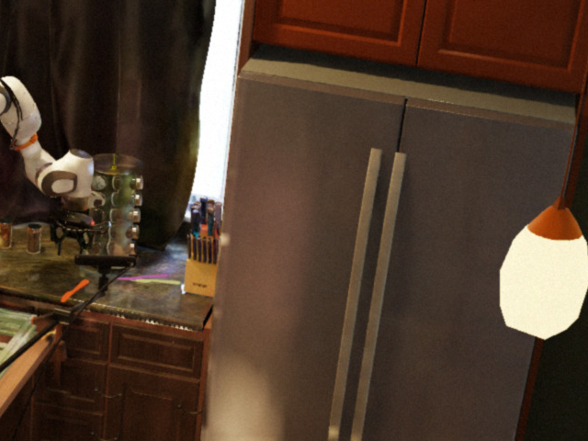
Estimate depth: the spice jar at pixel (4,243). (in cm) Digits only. 452
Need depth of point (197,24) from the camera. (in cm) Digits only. 451
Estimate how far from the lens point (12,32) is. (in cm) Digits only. 458
